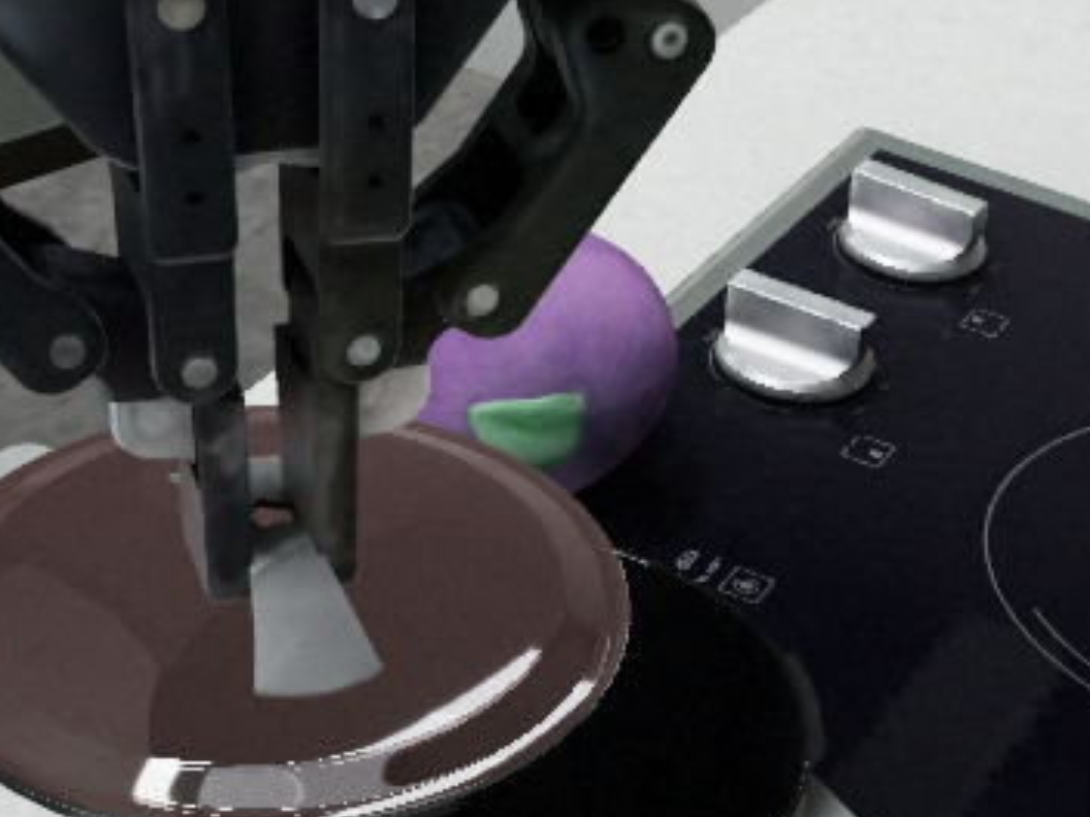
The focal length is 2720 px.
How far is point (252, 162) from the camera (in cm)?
37.6
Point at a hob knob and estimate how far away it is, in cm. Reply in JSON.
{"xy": [918, 221], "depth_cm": 76.7}
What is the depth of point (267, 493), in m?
0.43
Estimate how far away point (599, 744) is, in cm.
55.0
